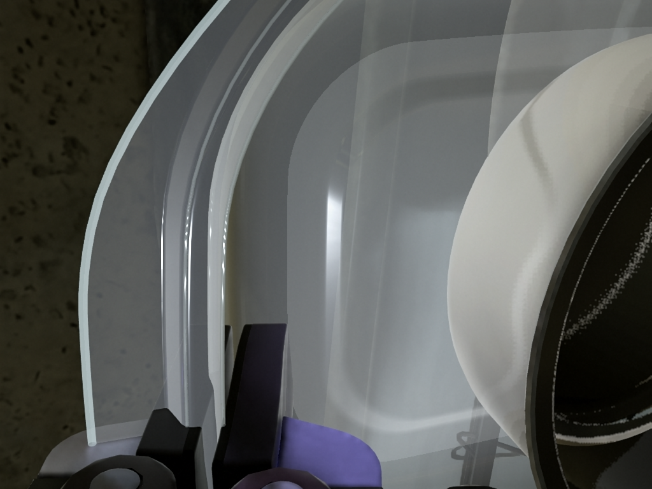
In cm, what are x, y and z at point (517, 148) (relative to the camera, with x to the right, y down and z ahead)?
(3.5, -1.8, 14.4)

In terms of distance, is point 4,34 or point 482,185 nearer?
point 482,185

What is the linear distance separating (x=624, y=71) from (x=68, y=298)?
20.3 centimetres

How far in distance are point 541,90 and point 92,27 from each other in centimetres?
15.5

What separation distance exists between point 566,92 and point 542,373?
2.11 inches

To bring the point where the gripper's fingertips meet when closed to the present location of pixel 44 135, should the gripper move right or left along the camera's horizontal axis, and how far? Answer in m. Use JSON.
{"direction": "left", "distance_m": 0.078}

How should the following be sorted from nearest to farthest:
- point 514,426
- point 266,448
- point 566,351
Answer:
point 266,448
point 514,426
point 566,351

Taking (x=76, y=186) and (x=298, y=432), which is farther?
(x=76, y=186)

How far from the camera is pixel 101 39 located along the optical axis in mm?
250

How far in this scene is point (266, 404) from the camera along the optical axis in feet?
0.33

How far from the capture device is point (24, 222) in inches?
10.18

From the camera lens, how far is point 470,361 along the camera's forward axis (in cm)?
15.4

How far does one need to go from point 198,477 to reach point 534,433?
0.06 meters

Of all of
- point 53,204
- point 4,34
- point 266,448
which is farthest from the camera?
point 53,204

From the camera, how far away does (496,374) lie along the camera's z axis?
14.3 cm

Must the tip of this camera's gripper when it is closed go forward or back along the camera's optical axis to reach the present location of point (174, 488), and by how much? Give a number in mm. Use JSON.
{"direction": "back", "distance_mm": 45}

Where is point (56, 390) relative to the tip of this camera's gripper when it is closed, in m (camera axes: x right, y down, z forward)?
(-0.084, 0.031, 0.156)

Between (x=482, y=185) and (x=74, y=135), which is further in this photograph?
(x=74, y=135)

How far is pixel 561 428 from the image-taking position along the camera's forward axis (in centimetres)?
18.6

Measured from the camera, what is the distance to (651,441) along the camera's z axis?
187mm

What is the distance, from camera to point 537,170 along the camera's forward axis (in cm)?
13.6

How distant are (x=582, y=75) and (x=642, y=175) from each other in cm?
3.9

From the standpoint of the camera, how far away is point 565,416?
0.19m

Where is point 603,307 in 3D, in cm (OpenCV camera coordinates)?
(6.4, 1.5, 18.2)

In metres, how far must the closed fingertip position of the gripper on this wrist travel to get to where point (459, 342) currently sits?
0.05

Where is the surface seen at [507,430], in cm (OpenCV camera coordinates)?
(3.6, 3.6, 15.4)
